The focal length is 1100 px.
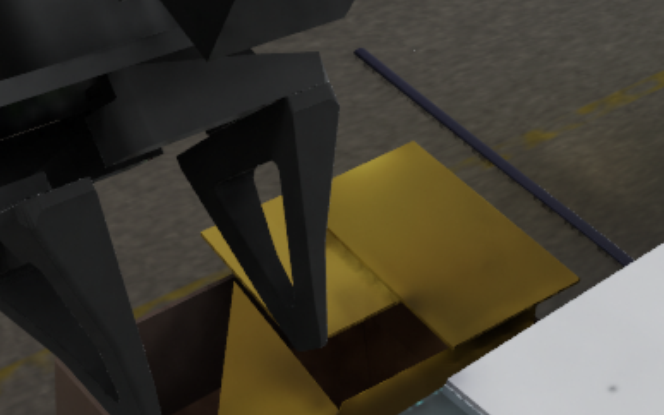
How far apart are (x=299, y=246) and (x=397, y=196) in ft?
3.38

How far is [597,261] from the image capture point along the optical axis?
213.5 centimetres

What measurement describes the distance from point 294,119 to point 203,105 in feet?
0.10

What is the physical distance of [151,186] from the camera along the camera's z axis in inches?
83.49

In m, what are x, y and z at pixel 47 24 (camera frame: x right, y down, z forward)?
(-0.074, -0.047, 0.288)

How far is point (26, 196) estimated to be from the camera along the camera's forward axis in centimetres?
28.2

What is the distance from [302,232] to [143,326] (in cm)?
92.0

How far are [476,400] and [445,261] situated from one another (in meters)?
0.56

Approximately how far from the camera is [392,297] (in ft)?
4.03

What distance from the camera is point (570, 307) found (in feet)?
2.63

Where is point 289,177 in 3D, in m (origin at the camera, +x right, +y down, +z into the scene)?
(-0.013, -0.009, 0.324)

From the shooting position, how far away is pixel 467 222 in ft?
4.38

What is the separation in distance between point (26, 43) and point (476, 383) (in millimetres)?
497

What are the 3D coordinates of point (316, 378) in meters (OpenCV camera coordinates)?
(-0.020, 0.226, 1.440)

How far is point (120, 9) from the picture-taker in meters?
0.29

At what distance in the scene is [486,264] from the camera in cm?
127.4

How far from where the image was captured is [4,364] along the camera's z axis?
1706mm
